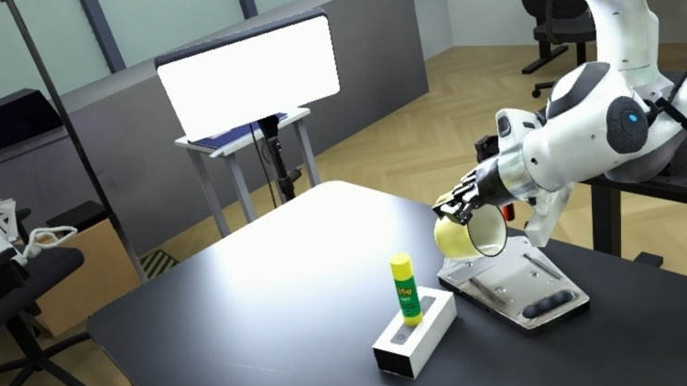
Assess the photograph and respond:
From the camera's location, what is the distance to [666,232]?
2.180 m

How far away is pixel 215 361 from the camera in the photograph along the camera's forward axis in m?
0.973

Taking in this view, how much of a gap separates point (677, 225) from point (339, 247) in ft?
5.450

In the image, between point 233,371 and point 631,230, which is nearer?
point 233,371

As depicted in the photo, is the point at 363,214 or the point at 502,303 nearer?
the point at 502,303

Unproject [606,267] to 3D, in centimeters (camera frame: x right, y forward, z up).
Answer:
(44.5, 94.1, -12.6)

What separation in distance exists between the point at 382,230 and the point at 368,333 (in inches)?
13.11

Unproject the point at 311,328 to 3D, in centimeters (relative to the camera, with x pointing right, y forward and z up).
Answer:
(-5.4, 98.9, -23.6)

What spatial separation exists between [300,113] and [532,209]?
3.790 feet

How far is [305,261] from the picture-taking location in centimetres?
119.8

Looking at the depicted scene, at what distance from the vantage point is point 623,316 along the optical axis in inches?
32.71

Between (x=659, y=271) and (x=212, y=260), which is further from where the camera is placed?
(x=212, y=260)

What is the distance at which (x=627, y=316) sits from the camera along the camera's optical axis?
82.7cm

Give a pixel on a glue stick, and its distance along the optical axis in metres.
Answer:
(408, 297), 0.838 metres

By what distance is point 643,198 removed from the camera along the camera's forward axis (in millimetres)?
2433

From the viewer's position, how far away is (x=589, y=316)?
849 millimetres

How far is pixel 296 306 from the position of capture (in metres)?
1.059

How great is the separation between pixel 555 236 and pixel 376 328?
5.327ft

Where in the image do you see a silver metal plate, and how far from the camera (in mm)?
(526, 279), 934 mm
